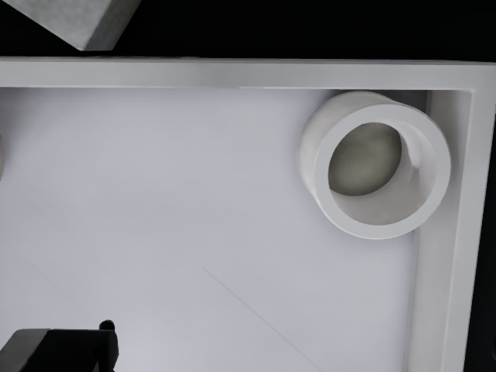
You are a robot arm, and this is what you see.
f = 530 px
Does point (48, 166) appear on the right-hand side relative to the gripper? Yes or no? no
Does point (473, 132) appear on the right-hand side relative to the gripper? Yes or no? yes
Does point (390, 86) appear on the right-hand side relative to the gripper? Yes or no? yes
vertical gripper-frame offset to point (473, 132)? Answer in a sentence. In the wrist camera image, the vertical offset of point (473, 132) from the gripper's pointing line is 3.1 centimetres up.
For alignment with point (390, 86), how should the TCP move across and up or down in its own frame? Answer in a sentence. The sideways and vertical offset from the gripper's axis to point (390, 86) is 2.2 centimetres right and 4.1 centimetres up.
